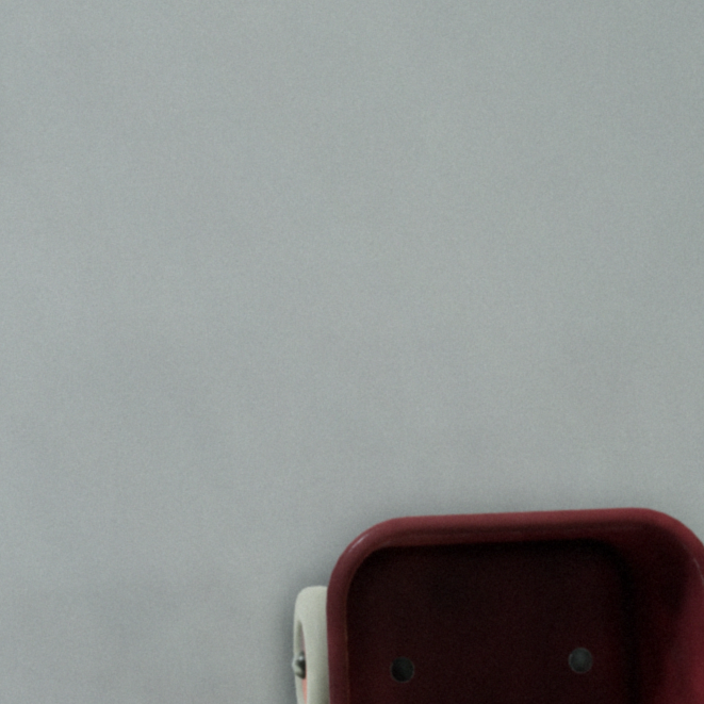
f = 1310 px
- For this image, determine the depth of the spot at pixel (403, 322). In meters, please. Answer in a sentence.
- It's 0.205 metres away.
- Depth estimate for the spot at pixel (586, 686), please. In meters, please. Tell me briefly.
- 0.180 metres from the camera.
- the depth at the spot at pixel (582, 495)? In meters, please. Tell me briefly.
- Approximately 0.207 metres.
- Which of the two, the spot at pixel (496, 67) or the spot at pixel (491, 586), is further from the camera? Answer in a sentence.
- It would be the spot at pixel (496, 67).
